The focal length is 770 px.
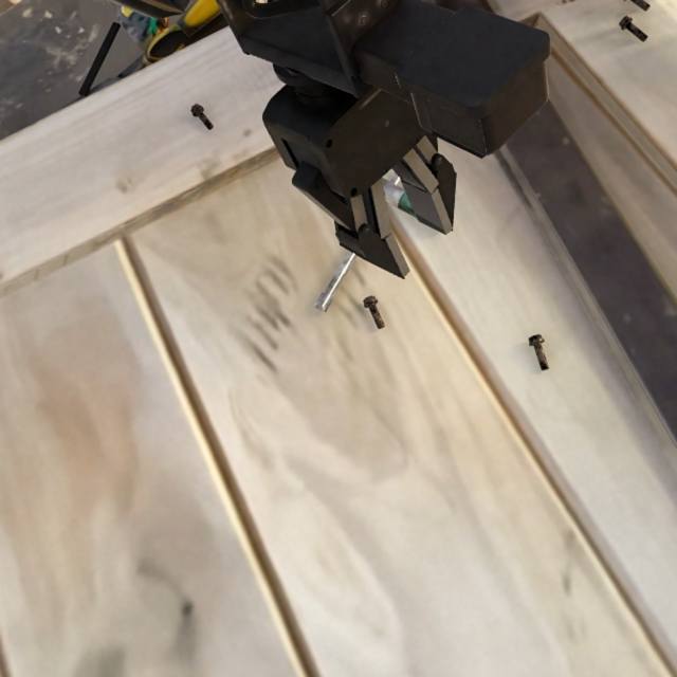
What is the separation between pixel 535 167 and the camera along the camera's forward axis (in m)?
0.567

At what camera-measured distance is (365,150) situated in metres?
0.393

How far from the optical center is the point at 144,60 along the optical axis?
88.4 cm

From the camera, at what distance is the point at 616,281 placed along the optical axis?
1.713 feet

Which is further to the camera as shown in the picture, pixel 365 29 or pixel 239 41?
pixel 239 41

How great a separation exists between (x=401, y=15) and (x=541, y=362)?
266mm

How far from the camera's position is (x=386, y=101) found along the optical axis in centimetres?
38.7

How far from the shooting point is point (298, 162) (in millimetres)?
421

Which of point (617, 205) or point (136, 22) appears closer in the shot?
point (617, 205)

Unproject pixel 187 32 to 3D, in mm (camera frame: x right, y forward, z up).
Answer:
(-169, 861, 342)

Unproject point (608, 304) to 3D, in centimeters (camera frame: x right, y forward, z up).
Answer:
(18.1, 51.7, 2.3)

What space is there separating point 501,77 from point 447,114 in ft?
0.081

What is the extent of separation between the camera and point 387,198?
0.577 meters

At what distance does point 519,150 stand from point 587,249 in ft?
0.313

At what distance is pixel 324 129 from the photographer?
37.5cm

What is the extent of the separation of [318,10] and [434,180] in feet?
0.400

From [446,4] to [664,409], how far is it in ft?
1.238

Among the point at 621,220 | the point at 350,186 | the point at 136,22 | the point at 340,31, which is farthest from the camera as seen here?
the point at 136,22

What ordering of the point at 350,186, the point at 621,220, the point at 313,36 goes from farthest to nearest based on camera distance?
the point at 621,220, the point at 350,186, the point at 313,36

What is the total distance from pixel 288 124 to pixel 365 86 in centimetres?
6.0

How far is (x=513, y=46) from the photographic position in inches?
11.61

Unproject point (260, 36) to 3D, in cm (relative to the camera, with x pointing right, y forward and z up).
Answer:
(-3.9, 38.7, 15.2)

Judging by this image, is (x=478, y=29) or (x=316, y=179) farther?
(x=316, y=179)
